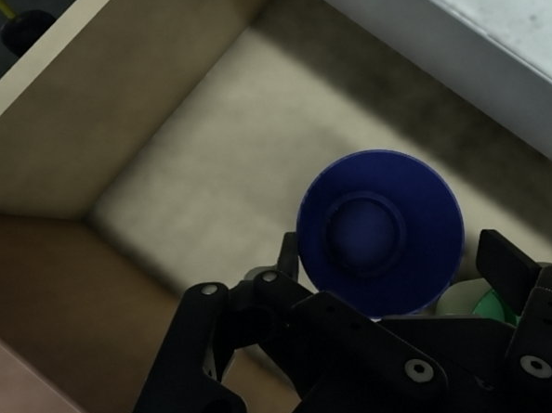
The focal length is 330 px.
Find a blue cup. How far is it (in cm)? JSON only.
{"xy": [389, 262], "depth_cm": 20.8}
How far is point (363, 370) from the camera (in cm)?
7.3
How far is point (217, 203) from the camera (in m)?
0.245
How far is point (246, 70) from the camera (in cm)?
25.9
